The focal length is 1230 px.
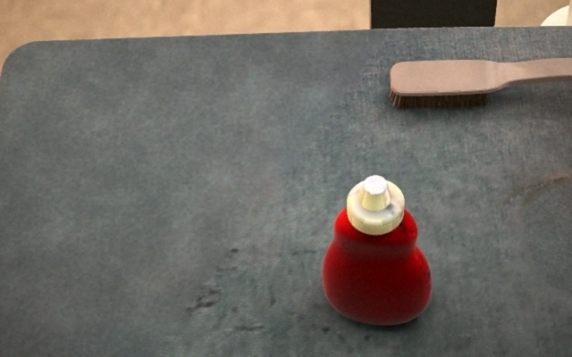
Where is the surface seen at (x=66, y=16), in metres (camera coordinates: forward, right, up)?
(2.261, -0.405, 0.299)

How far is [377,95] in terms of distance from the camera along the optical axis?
1.185 m

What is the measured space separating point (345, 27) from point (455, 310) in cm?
121.6

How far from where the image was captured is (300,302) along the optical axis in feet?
3.479

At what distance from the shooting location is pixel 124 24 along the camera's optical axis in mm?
2240

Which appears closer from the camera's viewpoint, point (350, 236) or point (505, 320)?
point (350, 236)

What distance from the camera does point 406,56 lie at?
1211mm

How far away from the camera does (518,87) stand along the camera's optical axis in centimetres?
117.9

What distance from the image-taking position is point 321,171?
1.138m

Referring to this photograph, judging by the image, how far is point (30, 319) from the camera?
1069 mm

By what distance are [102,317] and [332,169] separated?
0.252 metres

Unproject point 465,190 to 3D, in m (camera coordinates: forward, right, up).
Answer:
(1.115, 0.163, -0.011)

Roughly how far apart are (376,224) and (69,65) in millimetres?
457

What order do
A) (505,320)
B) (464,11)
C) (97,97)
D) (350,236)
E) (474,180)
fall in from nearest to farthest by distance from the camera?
(350,236)
(505,320)
(474,180)
(97,97)
(464,11)

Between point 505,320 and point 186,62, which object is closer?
point 505,320

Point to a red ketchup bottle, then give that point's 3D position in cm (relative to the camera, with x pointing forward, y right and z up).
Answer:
(365,265), at (96.5, 6.3, -6.9)

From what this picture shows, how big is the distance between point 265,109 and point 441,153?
0.176 meters

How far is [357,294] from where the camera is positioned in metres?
0.998

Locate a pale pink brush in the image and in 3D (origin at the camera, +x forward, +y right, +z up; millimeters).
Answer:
(414,79), at (1153, 121, 93)
